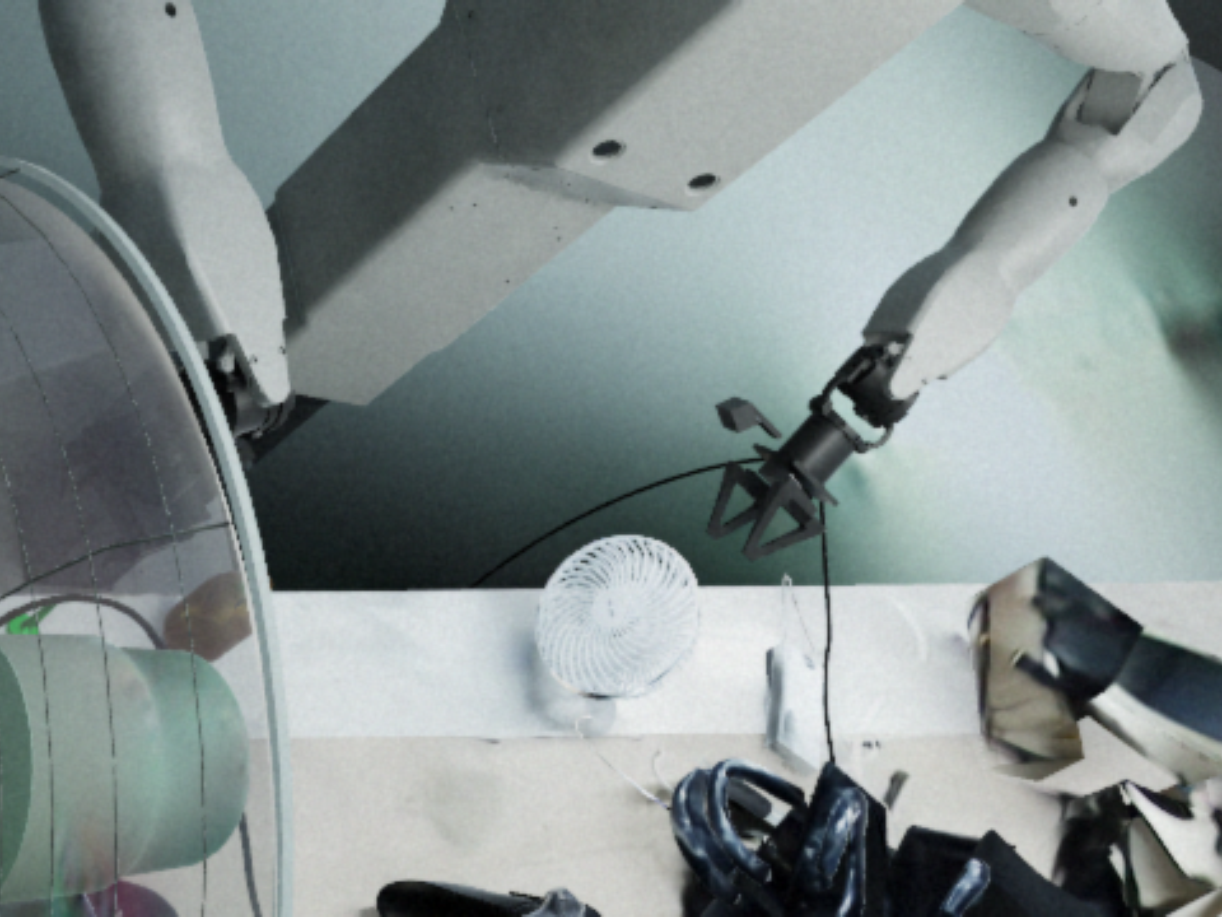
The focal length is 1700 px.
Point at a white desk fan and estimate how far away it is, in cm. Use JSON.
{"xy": [614, 625], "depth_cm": 166.5}
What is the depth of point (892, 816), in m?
2.081
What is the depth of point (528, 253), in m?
1.619
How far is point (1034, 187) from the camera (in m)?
1.714
